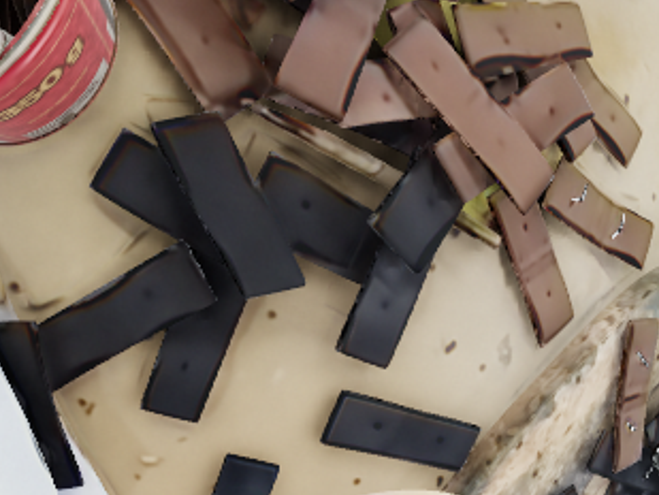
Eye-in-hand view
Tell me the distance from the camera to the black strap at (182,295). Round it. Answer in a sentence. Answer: The depth is 14 centimeters.
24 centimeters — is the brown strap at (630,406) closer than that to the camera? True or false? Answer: True.
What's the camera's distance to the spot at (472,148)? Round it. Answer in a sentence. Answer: It's roughly 14 centimeters from the lens.
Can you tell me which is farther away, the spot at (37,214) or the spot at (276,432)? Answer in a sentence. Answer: The spot at (276,432) is further.
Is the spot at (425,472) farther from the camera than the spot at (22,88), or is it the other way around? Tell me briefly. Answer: The spot at (425,472), I'd say.
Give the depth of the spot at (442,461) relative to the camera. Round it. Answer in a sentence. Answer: I'd estimate 18 centimeters.
